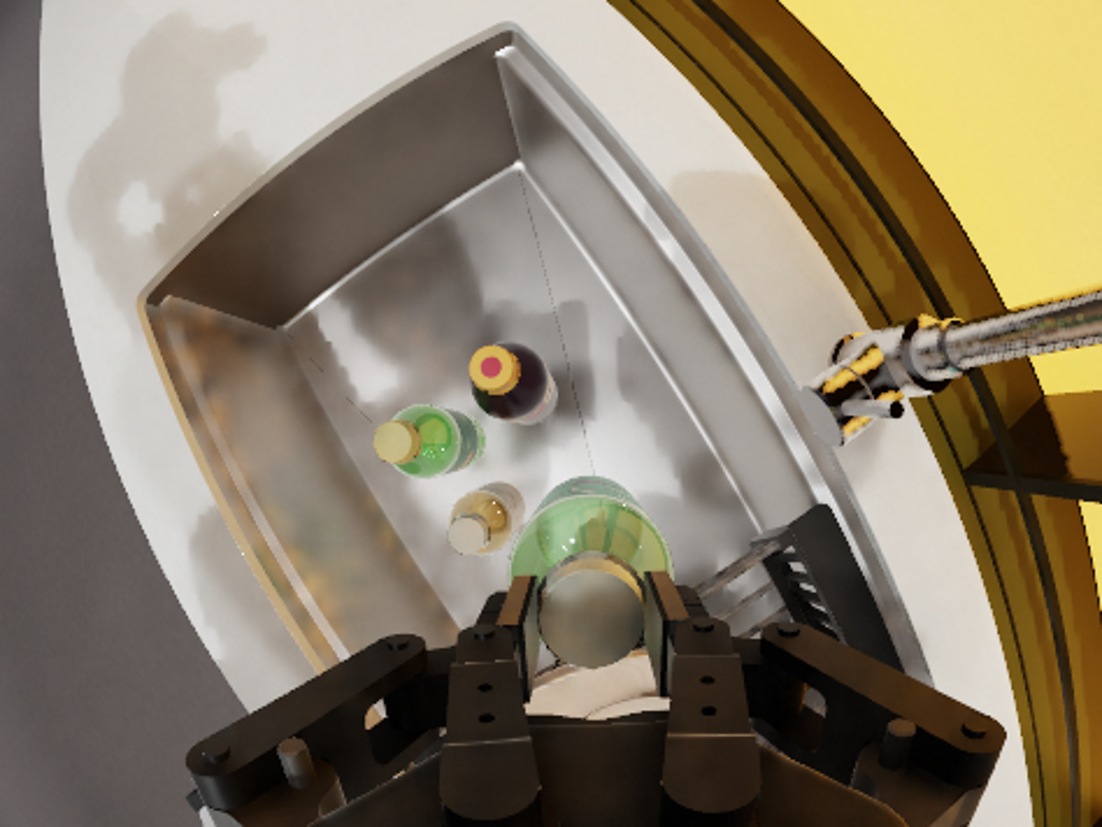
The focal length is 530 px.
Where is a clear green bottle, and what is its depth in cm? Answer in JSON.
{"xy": [452, 447], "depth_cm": 42.2}
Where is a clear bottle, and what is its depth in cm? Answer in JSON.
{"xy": [482, 500], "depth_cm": 43.6}
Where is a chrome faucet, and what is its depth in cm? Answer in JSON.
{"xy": [861, 384], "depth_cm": 25.5}
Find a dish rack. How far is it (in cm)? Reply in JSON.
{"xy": [824, 558], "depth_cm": 36.6}
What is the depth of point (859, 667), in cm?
8.5
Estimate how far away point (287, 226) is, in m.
0.427
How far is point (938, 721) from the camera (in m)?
0.064
